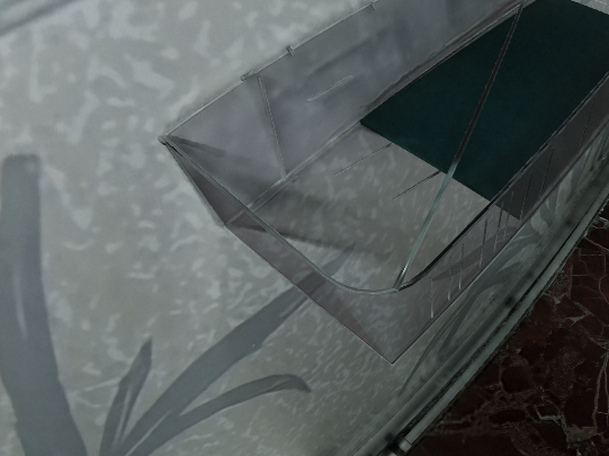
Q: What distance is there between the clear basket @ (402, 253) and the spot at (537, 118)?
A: Around 112 millimetres.
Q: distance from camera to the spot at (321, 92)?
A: Estimated at 232 millimetres.
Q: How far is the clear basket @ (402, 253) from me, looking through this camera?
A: 206 millimetres, roughly.
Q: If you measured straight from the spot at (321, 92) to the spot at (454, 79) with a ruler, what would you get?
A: Best guess: 90 millimetres.
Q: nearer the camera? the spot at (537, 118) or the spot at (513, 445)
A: That would be the spot at (537, 118).
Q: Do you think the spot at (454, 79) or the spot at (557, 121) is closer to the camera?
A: It's the spot at (557, 121).
